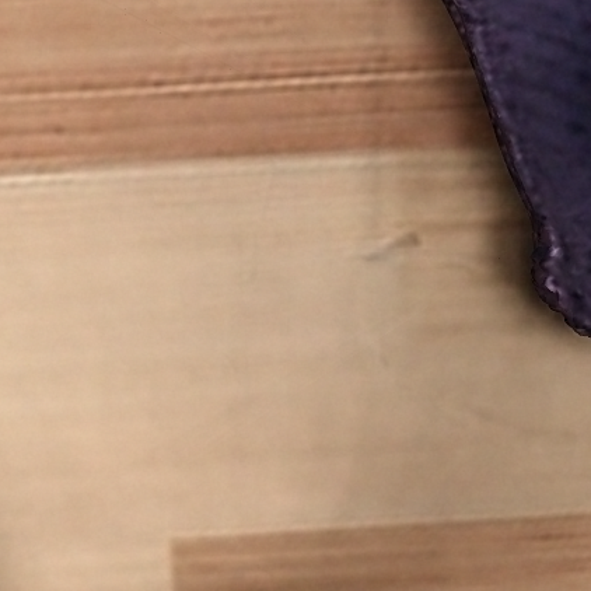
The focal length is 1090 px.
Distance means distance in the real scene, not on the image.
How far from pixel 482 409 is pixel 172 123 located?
6.7 cm

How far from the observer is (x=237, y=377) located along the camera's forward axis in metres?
0.173

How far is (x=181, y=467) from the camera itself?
174 mm

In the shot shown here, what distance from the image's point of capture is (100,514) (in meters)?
0.173

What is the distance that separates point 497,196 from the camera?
17.3cm

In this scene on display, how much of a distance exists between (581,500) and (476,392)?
25 mm

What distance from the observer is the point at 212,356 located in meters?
0.172

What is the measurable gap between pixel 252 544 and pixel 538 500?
47 mm

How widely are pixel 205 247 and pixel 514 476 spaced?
0.204 feet

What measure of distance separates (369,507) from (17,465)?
0.187 feet

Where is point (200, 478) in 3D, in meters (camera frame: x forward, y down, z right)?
(0.174, 0.029, -0.015)

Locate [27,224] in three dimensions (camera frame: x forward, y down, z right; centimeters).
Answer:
(16.9, -1.1, -4.2)

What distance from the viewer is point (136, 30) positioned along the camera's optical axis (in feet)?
0.550

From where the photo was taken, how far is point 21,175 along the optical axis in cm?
16.8

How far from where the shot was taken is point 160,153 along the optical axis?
0.169 meters

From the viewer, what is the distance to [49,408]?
0.563ft

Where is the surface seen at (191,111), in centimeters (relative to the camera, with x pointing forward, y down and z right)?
(16.9, -2.9, -1.6)

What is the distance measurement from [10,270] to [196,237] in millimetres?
30
